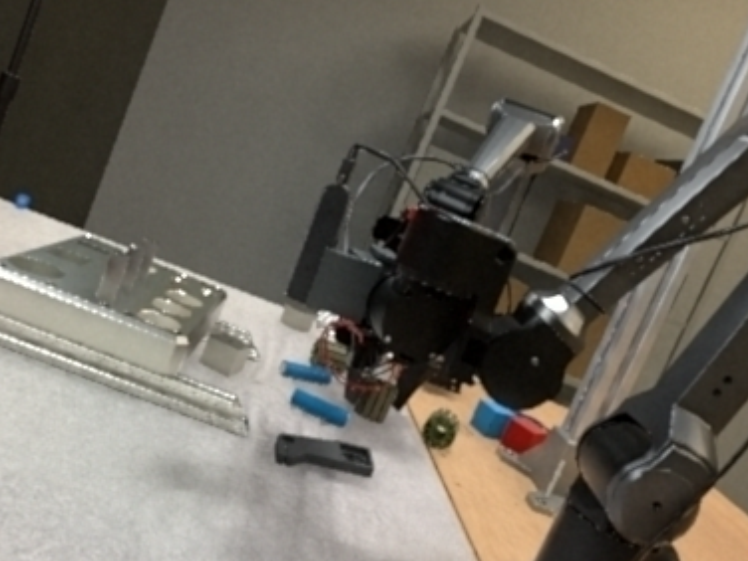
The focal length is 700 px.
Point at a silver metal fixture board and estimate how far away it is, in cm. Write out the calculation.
Position in the image: (132, 333)
Opposite edges: (69, 370), (116, 246)
Size in pixels = √((116 − 69)² + (370 − 246)²) = 133 px
Real size ≈ 11.5 cm
Depth = focal length × real size ÷ size in pixels = 700 × 11.5 ÷ 133 = 60.5 cm
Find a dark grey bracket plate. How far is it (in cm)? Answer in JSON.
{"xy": [291, 446], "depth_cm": 61.8}
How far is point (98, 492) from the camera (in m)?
0.459
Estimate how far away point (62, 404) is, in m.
0.553
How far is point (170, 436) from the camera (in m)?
0.574
